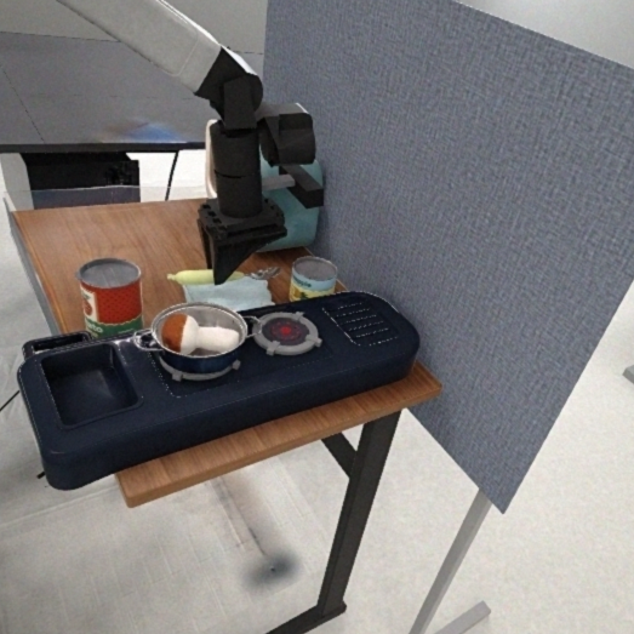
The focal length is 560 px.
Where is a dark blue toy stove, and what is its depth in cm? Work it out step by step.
Pixel: (340, 336)
Opposite edges: (29, 422), (395, 307)
Apparent size = √((395 − 29)² + (422 − 307)²) = 384 px
Actual size ≈ 45.1 cm
Depth = focal length × actual size / apparent size = 560 × 45.1 / 384 = 65.8 cm
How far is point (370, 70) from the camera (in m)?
0.74
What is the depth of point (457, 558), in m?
0.84
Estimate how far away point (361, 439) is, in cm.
83.2
